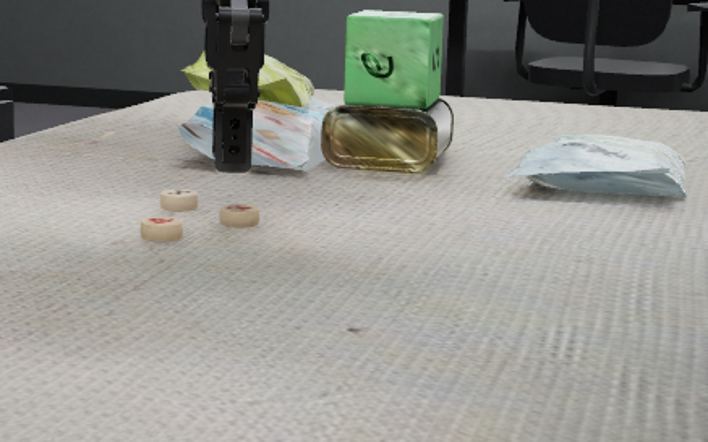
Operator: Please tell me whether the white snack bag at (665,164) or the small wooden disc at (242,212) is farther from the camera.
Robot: the white snack bag
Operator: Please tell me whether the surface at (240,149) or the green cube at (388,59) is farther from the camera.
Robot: the green cube at (388,59)
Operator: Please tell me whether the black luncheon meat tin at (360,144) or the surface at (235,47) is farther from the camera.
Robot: the black luncheon meat tin at (360,144)
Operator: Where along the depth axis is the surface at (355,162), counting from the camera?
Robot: 1122 millimeters
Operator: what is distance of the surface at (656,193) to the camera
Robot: 1049 millimeters
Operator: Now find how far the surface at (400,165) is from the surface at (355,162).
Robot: 36 millimeters
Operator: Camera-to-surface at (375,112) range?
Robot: 1111 millimeters
